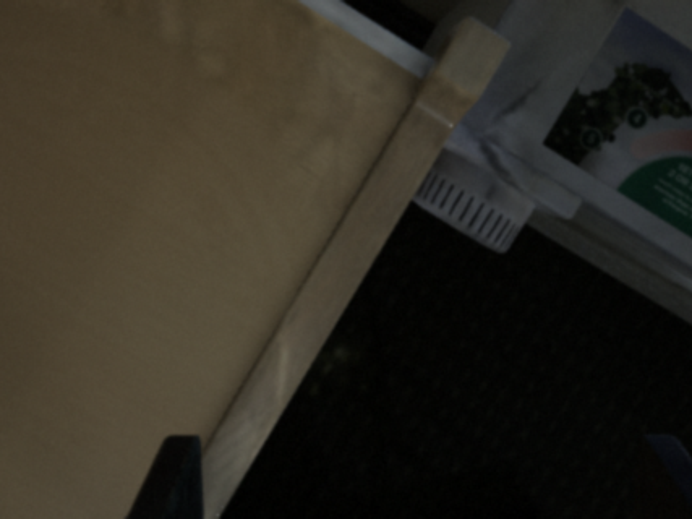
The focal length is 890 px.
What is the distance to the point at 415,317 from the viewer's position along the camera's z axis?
1.06 meters

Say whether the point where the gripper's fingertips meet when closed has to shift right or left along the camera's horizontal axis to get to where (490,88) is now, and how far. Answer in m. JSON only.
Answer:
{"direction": "right", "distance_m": 0.054}

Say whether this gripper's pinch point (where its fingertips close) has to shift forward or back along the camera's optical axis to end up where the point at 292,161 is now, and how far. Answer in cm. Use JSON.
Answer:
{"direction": "forward", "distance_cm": 15.0}

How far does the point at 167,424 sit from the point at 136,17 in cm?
15.4

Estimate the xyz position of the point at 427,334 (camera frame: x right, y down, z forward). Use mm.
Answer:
(97, 90, 1066)

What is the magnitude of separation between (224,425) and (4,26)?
0.17m

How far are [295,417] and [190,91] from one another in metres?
0.78

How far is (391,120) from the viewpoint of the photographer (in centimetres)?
33.7

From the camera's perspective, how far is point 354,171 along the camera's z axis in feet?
1.11

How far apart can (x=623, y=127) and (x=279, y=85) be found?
18.4 cm

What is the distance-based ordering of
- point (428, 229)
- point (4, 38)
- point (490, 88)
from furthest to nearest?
point (428, 229) → point (490, 88) → point (4, 38)

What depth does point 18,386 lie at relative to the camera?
13.57 inches

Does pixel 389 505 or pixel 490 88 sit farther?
pixel 389 505

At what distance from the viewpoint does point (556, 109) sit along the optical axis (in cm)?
42.5

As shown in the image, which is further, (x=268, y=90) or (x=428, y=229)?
(x=428, y=229)

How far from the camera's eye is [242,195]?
33.8cm

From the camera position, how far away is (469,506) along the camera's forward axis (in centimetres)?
109.7

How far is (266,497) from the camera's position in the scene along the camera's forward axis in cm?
108.2

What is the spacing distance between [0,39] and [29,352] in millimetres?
116

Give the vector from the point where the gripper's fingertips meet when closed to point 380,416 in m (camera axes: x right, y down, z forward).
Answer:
(0.026, 0.149, 0.888)

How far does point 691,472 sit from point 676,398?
1011mm

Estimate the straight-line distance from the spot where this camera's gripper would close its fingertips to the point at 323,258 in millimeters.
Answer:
159

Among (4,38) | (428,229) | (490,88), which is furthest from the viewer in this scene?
(428,229)

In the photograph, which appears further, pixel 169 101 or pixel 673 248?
pixel 673 248

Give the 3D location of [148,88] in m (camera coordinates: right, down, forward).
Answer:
(-0.073, -0.063, 0.331)

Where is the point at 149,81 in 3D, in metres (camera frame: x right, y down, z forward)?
(-0.072, -0.066, 0.331)

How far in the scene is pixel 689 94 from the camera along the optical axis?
427 millimetres
